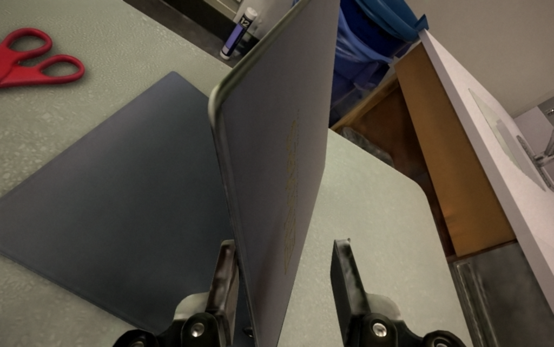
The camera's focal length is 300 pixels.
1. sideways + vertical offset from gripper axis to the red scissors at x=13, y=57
left 258 millimeters and up 56 millimeters
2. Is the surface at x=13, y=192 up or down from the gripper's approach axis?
down
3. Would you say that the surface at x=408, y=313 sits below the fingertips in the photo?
yes
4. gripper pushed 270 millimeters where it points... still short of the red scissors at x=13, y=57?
no
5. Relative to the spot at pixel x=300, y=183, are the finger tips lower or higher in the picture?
lower
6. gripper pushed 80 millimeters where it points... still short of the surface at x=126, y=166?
yes
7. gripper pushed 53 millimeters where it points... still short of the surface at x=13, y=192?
yes
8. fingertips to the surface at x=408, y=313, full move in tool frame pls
right 198 millimeters, down 312 millimeters and forward 180 millimeters
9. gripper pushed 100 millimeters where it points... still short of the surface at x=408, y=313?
yes
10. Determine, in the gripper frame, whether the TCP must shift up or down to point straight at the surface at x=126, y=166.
down
